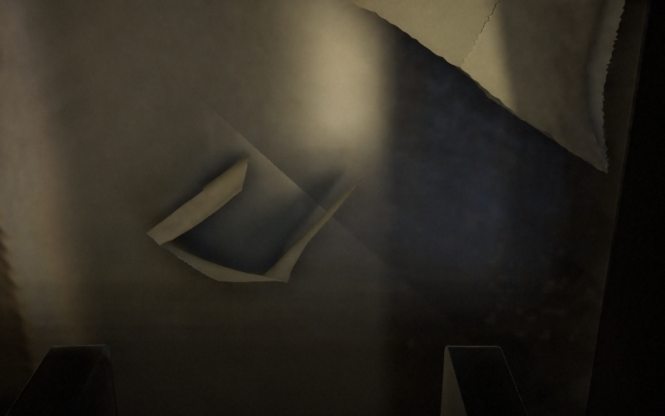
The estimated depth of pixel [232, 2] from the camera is 277 mm.
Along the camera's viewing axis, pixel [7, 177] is 306 mm out.
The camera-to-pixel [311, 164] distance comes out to 301 mm.
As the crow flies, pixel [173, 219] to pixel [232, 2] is 87 mm.
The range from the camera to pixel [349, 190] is 293 mm.
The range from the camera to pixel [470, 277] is 319 mm.
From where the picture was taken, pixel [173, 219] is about 290 mm away.
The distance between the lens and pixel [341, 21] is 278 mm.
